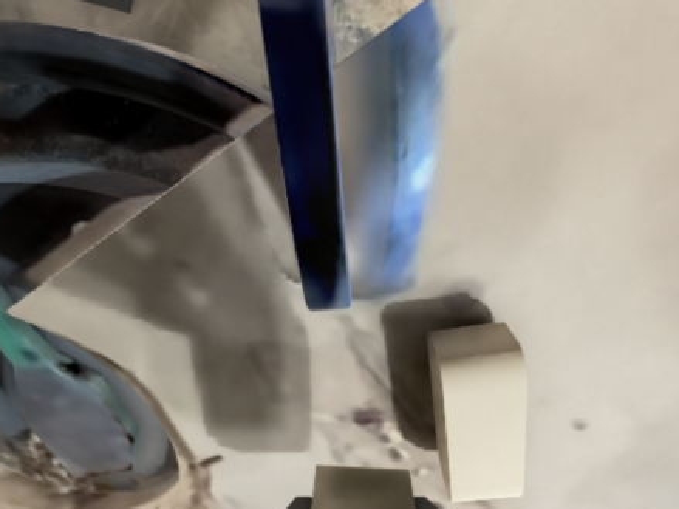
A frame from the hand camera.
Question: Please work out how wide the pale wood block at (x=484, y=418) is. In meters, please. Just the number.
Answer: 0.030

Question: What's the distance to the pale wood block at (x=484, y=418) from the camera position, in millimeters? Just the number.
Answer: 111

